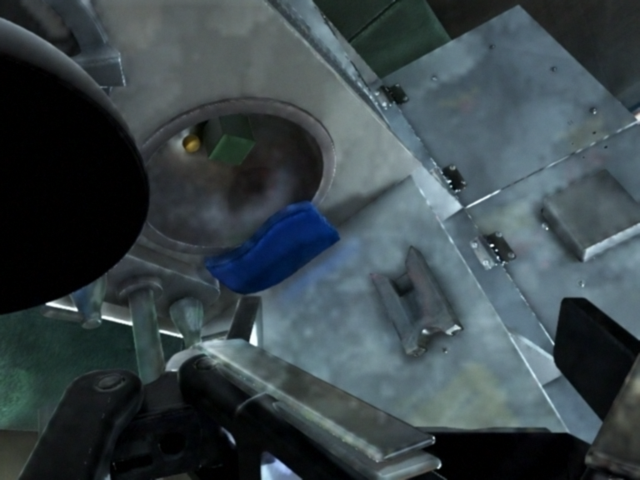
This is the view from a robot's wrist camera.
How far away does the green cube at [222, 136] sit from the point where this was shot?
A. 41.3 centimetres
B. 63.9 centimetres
A.
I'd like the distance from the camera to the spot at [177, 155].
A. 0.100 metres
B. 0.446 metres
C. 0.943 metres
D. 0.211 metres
B.
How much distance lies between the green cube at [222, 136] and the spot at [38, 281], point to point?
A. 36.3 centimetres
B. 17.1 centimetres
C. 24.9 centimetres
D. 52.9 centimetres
B.
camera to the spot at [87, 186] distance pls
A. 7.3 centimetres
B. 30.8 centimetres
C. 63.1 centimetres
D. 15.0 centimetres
B.
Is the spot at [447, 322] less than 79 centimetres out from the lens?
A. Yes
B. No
A.
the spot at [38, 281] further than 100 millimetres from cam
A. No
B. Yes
B.
